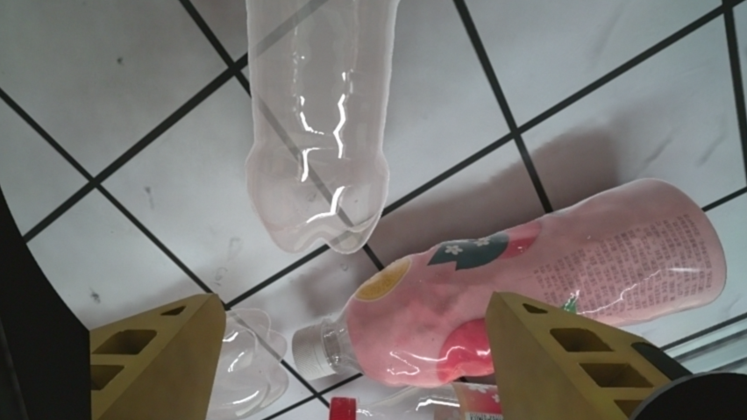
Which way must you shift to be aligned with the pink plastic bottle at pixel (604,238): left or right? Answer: right
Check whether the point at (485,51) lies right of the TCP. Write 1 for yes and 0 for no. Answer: 1
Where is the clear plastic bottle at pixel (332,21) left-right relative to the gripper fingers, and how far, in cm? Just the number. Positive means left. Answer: 0.6
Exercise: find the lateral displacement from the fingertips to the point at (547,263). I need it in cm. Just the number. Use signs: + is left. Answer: -8.7
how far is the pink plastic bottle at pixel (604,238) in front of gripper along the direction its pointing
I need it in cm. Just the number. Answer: 4.5
